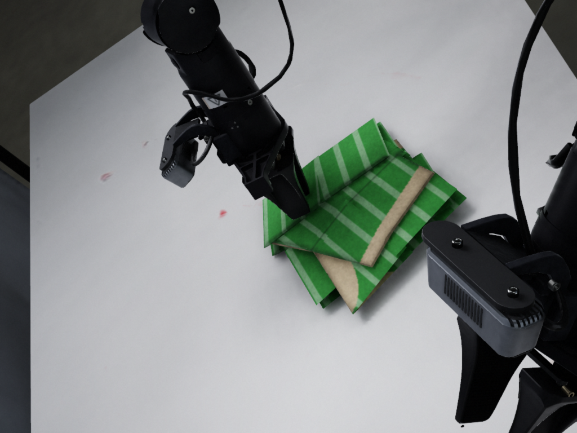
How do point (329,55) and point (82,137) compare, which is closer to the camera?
Point (329,55) is closest.

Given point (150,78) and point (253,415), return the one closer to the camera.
It's point (253,415).

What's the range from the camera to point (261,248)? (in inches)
Approximately 42.7 in.

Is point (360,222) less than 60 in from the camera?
yes

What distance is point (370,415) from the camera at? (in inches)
That's 34.9 in.

